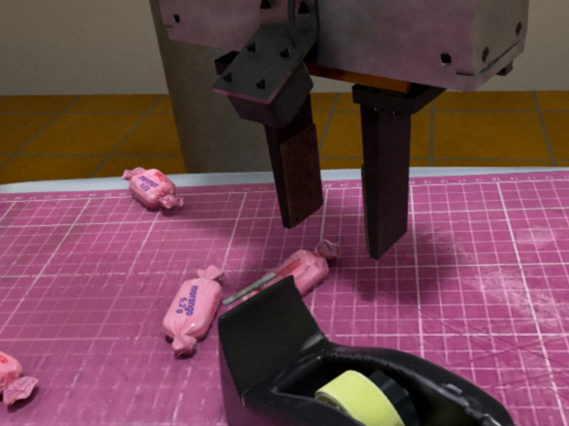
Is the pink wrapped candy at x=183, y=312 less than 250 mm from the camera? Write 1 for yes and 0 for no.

0

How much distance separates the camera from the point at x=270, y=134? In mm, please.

311

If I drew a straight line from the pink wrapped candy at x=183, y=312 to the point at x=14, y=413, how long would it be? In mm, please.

81

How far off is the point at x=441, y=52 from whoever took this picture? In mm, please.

225

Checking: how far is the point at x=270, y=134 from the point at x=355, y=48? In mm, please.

76

